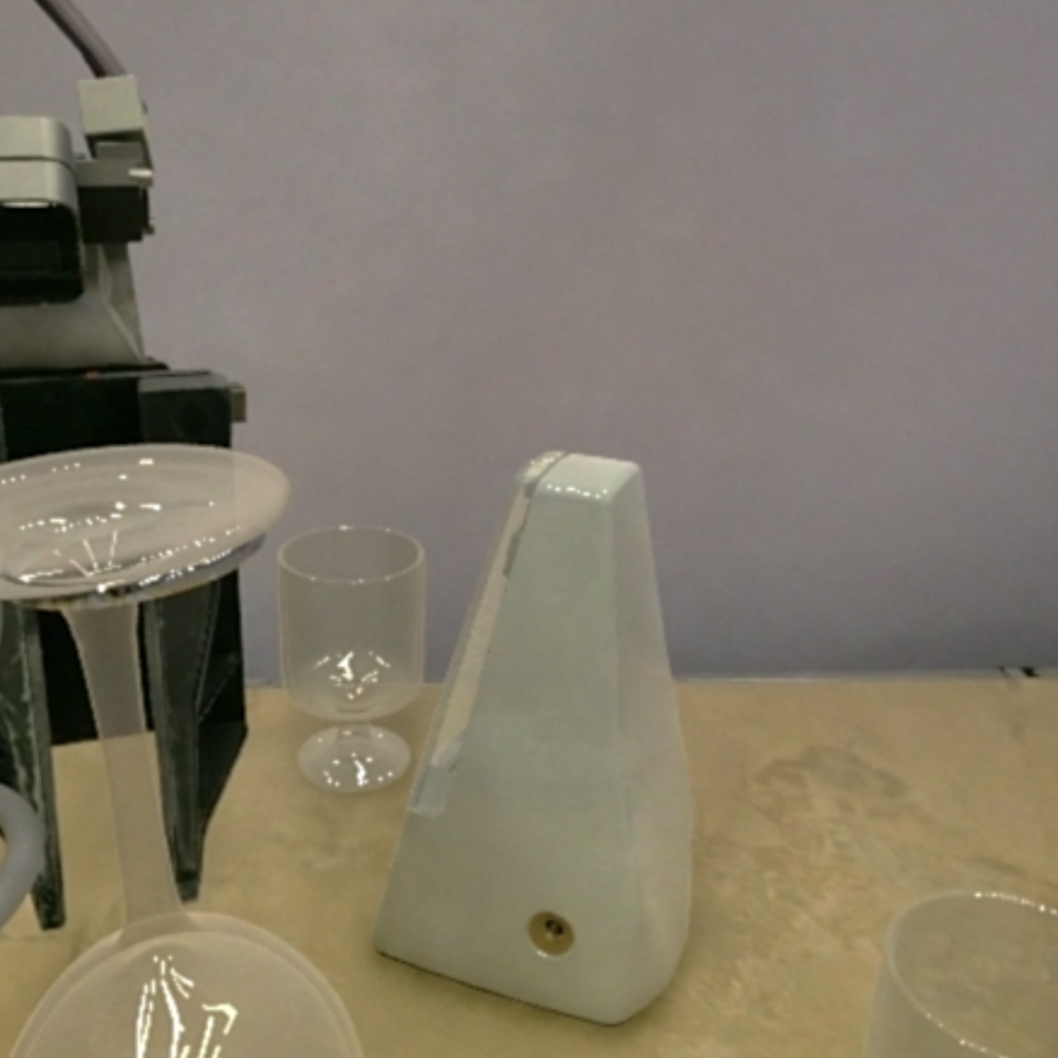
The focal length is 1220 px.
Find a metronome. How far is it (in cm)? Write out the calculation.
Position in the image: (518, 868)
Opposite edges: (509, 999), (649, 524)
Span in the image = √((649 − 509)² + (999 − 524)²) = 495 px
Physical span ≈ 18.6 cm
Depth = focal length × physical span / span in the image = 1220 × 18.6 / 495 = 45.8 cm
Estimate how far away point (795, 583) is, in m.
0.750
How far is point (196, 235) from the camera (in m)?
0.647
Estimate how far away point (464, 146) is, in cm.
64.2
